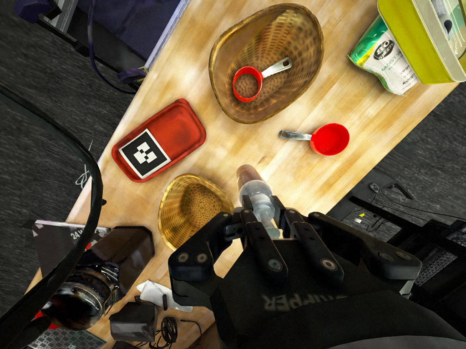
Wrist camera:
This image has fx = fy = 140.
the red cup at (276, 67) lateral offset from jaws: 2.4 in right.
the red rectangular tray at (179, 135) target offset from the fingertips: 6.5 in left; 3.3 in up; 8.3 in forward.
the red measuring cup at (337, 141) from gripper fingertips: 12.2 in.
gripper advance to level with the red cup at (276, 67): 7.2 in.
Up or down in image to aim the fingers at the red cup at (276, 67): Up.
